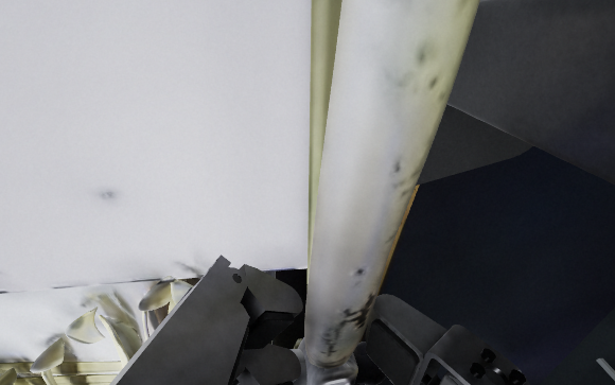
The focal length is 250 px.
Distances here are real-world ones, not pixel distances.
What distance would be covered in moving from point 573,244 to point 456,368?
6.264 ft

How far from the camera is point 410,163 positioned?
6.4cm

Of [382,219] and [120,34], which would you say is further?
[120,34]

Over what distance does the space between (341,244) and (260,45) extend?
0.338 ft

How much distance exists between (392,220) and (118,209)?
0.590ft

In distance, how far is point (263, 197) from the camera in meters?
0.169

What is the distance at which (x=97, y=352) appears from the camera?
0.294 metres

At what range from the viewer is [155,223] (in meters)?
0.177

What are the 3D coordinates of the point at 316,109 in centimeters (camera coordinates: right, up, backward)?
(0.5, 4.5, -13.6)

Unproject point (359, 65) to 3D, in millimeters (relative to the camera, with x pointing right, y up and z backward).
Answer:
(11, 26, -53)

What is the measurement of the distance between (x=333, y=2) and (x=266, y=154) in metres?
0.081

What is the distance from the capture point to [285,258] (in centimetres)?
20.0

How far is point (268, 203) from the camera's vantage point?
171 millimetres

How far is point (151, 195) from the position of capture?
164mm

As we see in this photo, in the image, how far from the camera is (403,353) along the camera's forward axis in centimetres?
9.2

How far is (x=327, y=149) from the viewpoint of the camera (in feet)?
0.219

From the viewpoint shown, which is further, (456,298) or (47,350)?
(456,298)

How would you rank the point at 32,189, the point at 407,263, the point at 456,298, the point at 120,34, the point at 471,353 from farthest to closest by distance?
the point at 456,298
the point at 407,263
the point at 32,189
the point at 120,34
the point at 471,353

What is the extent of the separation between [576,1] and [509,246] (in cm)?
152.0

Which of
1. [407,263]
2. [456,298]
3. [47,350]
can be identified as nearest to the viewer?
[47,350]

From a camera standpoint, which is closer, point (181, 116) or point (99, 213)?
point (181, 116)

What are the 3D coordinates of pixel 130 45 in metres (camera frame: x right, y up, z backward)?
(-0.083, 0.069, -0.120)
